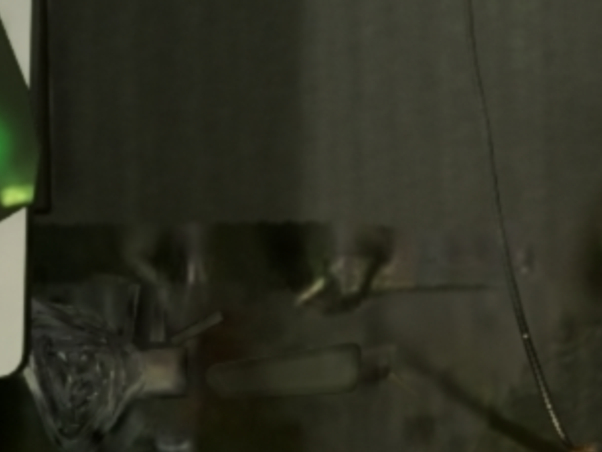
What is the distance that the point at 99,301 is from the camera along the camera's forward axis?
121.77 inches

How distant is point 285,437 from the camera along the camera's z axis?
10.091 feet

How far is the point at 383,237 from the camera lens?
308.5 centimetres

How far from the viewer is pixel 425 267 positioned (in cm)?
308.1

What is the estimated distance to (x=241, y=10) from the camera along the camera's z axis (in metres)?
3.107

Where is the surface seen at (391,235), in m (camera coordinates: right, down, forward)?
(0.071, 0.008, 3.085)

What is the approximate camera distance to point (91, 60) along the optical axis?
3.110m

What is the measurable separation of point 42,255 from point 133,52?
0.175 m

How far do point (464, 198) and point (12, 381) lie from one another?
0.382m

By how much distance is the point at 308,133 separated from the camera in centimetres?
309.5

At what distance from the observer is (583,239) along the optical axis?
121.12 inches

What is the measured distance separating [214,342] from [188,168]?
13.8 centimetres

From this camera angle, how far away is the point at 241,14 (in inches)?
122.30

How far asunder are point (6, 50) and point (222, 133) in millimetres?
854

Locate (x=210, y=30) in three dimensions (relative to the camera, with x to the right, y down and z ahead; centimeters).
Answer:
(-7.1, -15.4, 310.7)

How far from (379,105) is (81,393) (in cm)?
32.6

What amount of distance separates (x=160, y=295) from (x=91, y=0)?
0.819ft

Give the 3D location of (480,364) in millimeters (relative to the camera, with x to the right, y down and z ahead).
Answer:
(140, 107, 3072)
